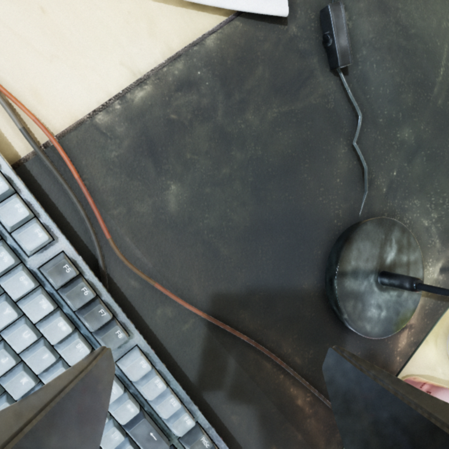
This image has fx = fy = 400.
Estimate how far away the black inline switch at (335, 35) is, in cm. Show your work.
Physical size ~ 5.6 cm
Endpoints: (330, 3), (341, 67)
Size in the image = sqrt((341 - 330)**2 + (67 - 3)**2) = 65 px
Distance = focal length * physical size / size in the image = 400 * 5.6 / 65 = 34.5 cm
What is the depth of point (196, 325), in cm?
33.2
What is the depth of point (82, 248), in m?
0.293
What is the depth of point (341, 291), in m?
0.372
